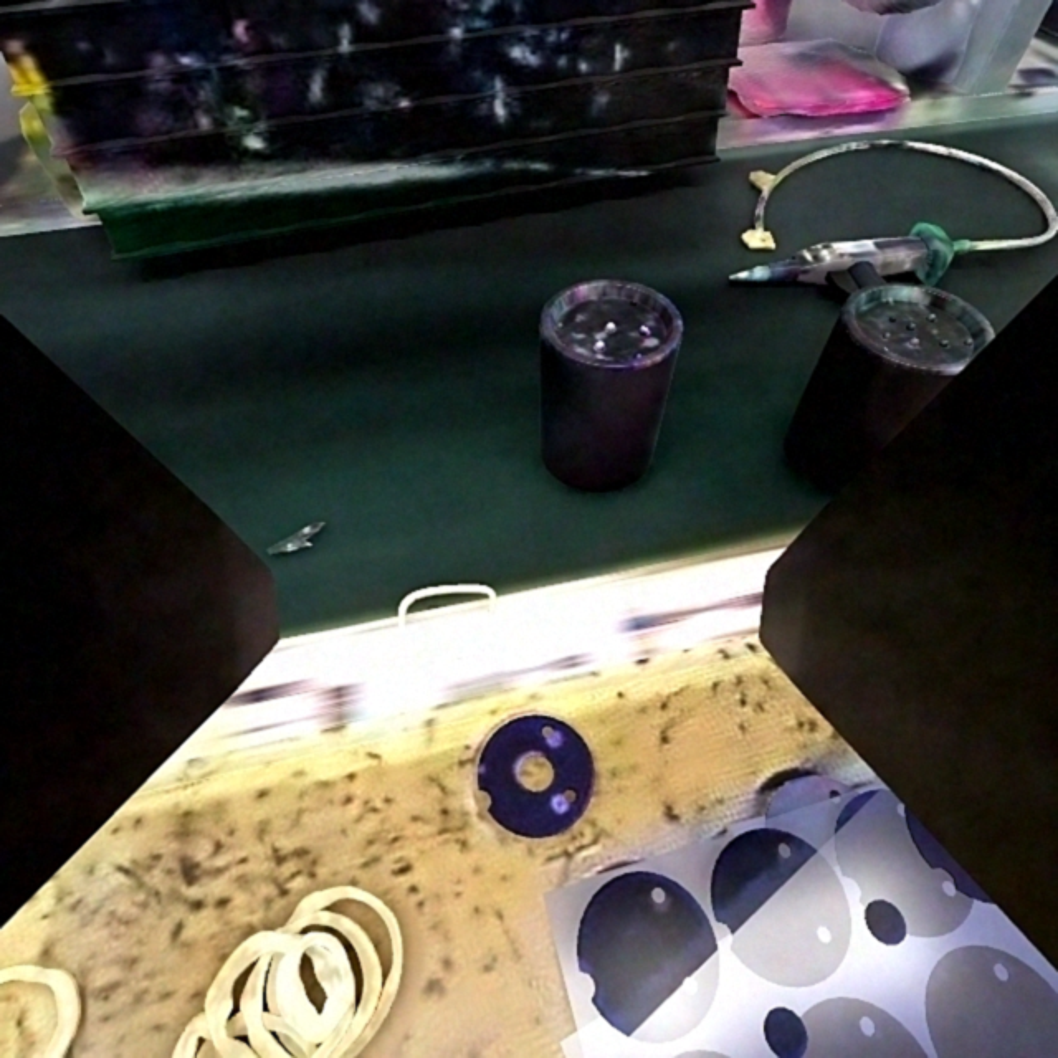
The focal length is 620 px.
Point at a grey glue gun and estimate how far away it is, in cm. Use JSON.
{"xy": [890, 253], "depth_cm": 47.9}
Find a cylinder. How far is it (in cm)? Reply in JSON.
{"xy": [619, 382], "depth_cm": 29.9}
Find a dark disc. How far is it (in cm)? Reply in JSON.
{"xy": [554, 817], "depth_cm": 24.2}
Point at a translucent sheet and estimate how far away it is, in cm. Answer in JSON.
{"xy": [711, 883], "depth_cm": 22.1}
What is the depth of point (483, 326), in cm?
46.7
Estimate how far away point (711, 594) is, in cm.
30.4
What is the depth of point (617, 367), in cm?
29.2
